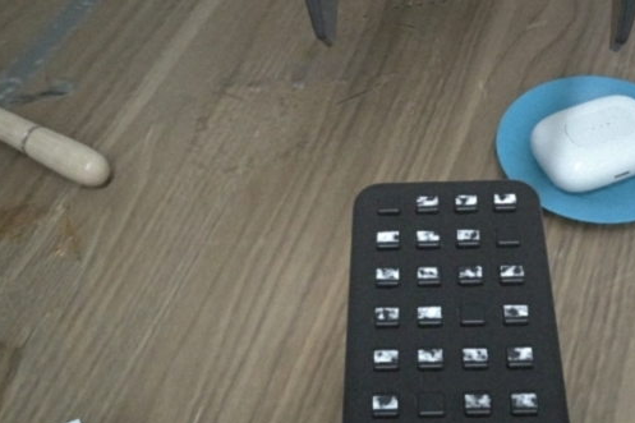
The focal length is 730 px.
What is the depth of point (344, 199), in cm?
35.9
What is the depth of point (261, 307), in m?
0.33
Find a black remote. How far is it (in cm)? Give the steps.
Position in the image: (433, 253)
Opposite edges: (344, 345), (559, 345)
Size in pixels = 559 − 344 = 215 px
True size ≈ 5.1 cm
Depth = focal length × true size ÷ size in pixels = 730 × 5.1 ÷ 215 = 17.3 cm
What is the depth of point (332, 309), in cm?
32.3
